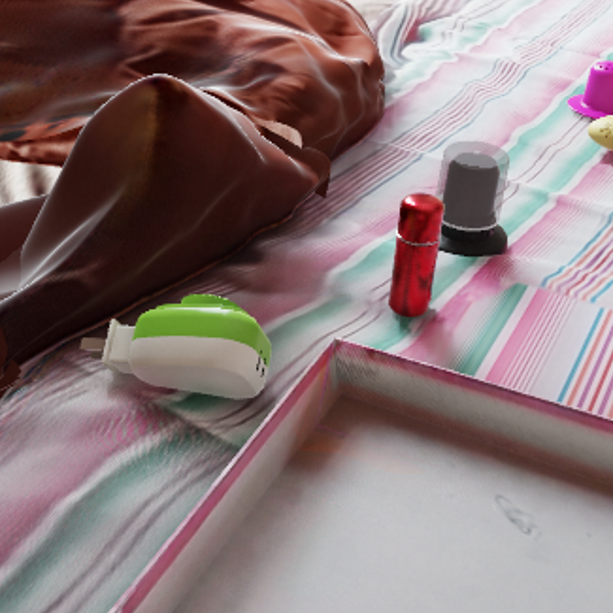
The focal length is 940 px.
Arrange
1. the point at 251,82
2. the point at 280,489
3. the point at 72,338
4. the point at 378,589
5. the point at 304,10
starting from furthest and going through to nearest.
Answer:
the point at 304,10, the point at 251,82, the point at 72,338, the point at 280,489, the point at 378,589

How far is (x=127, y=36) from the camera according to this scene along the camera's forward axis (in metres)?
0.745

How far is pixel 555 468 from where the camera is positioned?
442mm

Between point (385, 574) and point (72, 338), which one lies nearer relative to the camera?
point (385, 574)

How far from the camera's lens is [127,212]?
1.671ft

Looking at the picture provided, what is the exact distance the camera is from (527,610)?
37.0 cm

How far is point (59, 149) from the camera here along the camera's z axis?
2.182ft

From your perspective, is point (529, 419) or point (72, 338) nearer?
point (529, 419)

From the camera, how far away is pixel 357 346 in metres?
0.460

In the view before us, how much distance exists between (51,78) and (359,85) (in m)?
0.239

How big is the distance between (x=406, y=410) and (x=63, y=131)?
1.113 ft

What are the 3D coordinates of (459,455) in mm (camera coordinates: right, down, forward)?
(72, 71, 445)

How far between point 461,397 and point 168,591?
0.567ft

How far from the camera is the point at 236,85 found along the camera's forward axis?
0.674 metres

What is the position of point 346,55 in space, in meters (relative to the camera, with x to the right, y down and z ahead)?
(0.032, -0.208, 0.792)

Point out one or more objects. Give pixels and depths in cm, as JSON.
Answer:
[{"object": "rust brown cloth", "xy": [115, 217], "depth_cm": 50.7}, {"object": "shallow box lid", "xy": [478, 568], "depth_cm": 38.6}, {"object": "black gray container", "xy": [461, 182], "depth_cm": 58.8}, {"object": "magenta toy", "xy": [598, 87], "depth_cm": 82.6}]

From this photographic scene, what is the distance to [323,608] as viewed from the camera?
0.363 meters

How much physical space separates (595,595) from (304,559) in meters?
0.119
